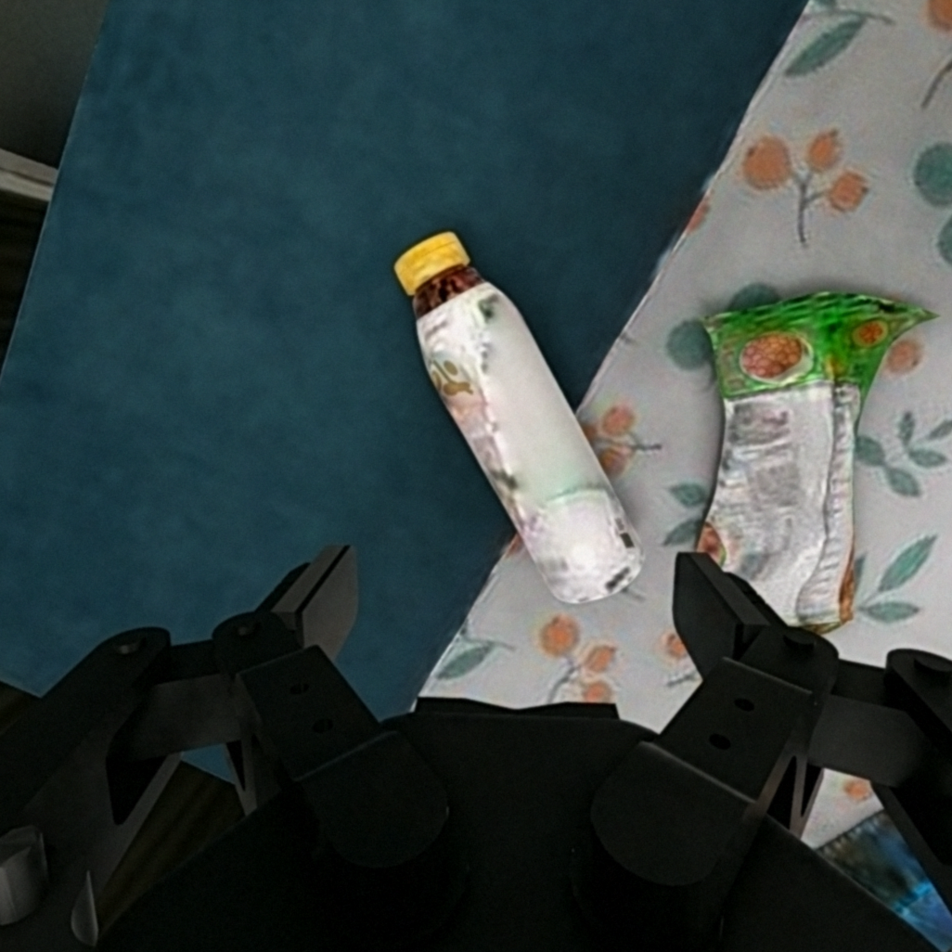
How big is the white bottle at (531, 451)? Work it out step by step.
Actual size ≈ 19.5 cm
Endpoints: (437, 273), (607, 595)
Size in the image = √((607 − 437)² + (595 − 273)²) = 364 px
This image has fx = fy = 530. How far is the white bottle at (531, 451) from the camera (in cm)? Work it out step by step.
Distance from the camera = focal length × actual size ÷ size in the image = 530 × 19.5 ÷ 364 = 28.4 cm
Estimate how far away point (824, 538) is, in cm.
31.4
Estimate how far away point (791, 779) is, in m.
0.07
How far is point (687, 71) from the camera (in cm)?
29.9
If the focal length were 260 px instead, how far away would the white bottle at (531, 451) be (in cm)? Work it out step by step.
Distance from the camera = focal length × actual size ÷ size in the image = 260 × 19.5 ÷ 364 = 13.9 cm
